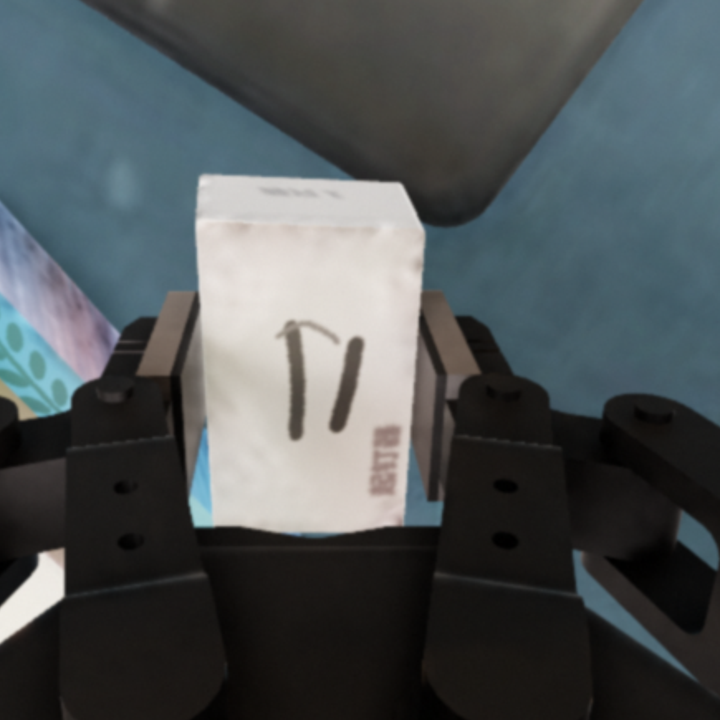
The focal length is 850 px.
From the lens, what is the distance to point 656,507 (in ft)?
0.37

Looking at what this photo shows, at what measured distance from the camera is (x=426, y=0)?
0.24 meters

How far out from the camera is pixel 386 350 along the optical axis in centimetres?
14.2

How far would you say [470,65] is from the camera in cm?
24.9

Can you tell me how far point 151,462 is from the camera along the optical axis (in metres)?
0.09

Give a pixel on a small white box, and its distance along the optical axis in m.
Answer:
(335, 379), 0.143 m

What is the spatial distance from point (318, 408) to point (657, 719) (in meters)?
0.08

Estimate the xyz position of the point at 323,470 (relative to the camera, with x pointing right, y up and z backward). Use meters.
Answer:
(-0.007, -0.019, -0.151)

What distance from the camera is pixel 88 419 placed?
108mm

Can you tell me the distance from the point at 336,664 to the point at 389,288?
0.07 meters

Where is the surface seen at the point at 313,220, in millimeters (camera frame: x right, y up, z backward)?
(-7, 22, -133)

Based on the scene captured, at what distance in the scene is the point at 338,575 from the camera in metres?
0.09

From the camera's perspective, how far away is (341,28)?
24.2 centimetres

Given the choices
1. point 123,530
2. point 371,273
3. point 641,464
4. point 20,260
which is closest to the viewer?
point 123,530

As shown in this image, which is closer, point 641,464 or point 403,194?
point 641,464

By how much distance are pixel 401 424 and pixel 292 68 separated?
0.459 feet

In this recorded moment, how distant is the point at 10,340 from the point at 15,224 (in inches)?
1.77

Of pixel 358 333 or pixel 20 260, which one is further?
pixel 20 260
